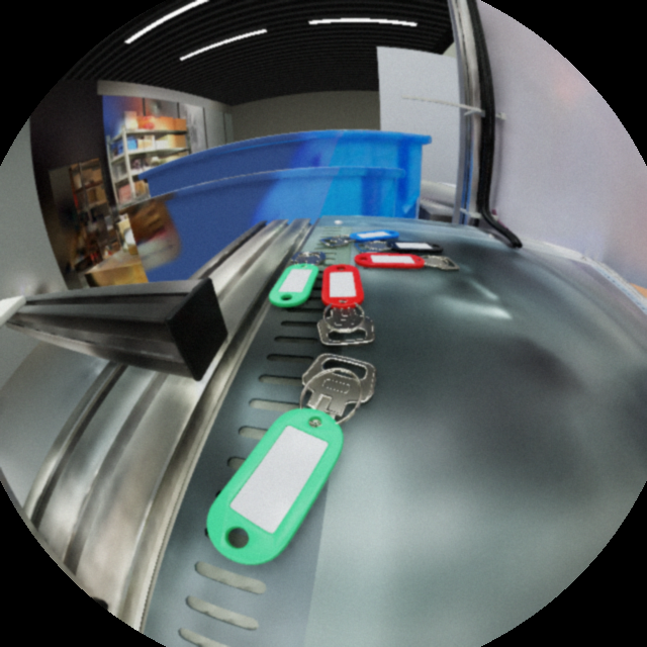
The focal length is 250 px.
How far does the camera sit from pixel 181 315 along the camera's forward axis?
75mm

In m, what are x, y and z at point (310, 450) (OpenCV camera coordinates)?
(-0.003, 0.034, 0.060)

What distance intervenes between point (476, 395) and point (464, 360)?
18 mm

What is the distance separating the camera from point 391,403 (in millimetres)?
75

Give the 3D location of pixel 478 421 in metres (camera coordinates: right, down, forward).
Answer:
(0.050, 0.032, 0.065)

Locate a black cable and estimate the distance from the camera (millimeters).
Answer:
[483,196], 237 millimeters

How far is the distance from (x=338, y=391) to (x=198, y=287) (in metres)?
0.06

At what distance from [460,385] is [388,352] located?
0.101ft

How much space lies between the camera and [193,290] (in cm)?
8.4

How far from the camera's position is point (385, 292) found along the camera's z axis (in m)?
0.13

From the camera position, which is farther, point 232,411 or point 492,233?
point 492,233

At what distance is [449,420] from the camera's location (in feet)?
0.22

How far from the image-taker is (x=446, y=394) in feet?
0.25

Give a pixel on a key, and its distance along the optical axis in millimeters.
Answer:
(296, 449), 61 millimeters

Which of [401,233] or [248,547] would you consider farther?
[401,233]

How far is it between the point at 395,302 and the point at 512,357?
0.210 ft

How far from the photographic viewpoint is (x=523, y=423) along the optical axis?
2.39 inches

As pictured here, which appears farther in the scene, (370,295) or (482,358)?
(370,295)

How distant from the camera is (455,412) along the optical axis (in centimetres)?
6.9
